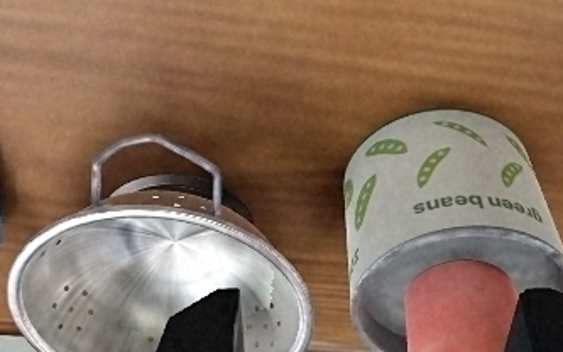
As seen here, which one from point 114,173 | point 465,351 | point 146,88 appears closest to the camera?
point 465,351

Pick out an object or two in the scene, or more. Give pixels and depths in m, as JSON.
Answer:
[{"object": "silver strainer", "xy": [168, 241], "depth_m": 0.271}]

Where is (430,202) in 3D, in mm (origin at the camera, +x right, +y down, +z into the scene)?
(41, 7, 206)

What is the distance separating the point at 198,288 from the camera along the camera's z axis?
28.3cm

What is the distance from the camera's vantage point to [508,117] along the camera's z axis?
23.8 cm

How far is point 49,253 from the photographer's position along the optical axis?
252 mm

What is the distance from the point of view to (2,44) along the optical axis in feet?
0.735

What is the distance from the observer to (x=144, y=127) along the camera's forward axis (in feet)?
0.802

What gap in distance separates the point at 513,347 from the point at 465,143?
11.6cm

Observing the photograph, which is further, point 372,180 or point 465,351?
point 372,180

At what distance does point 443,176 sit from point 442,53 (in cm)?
3.9

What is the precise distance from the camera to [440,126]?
22.9 centimetres

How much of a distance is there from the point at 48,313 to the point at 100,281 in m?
0.022

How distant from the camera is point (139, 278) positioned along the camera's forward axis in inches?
11.06

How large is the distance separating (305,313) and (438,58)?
9.1cm

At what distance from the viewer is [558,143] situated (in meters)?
0.245

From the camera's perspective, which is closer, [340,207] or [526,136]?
[526,136]

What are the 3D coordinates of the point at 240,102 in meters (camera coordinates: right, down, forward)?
(-0.013, -0.024, 0.237)
